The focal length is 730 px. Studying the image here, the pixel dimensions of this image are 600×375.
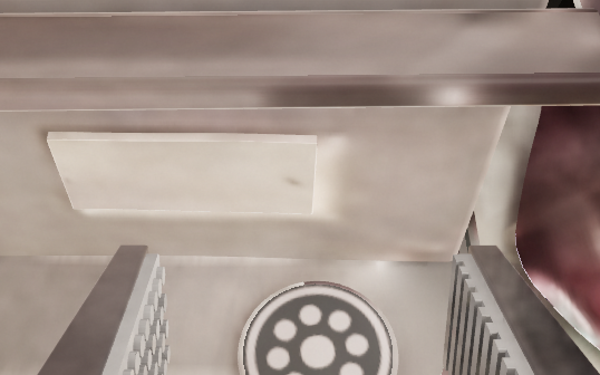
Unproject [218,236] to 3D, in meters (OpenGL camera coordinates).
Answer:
(-0.020, -0.012, -0.179)

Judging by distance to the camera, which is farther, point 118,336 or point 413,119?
point 413,119

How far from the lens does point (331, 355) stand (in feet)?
0.558

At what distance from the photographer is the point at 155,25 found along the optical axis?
11.2cm

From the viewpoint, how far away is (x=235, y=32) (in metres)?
0.112

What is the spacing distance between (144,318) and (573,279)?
0.115 meters

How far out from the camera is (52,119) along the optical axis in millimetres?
145

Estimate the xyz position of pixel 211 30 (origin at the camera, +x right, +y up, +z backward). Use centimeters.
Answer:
(-1.4, 2.4, -11.2)

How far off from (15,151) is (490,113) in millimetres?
98

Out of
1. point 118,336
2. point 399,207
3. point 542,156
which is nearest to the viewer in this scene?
point 118,336

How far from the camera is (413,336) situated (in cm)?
17.6

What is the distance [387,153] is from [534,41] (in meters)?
0.048

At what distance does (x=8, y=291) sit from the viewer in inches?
7.10

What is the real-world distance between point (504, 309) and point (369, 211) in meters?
0.067

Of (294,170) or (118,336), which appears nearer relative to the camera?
(118,336)

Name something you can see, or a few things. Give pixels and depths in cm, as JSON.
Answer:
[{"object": "grey machine", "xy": [387, 54], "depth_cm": 11.0}]

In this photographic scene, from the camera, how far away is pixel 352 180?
161 millimetres

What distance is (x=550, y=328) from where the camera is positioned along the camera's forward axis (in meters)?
0.101
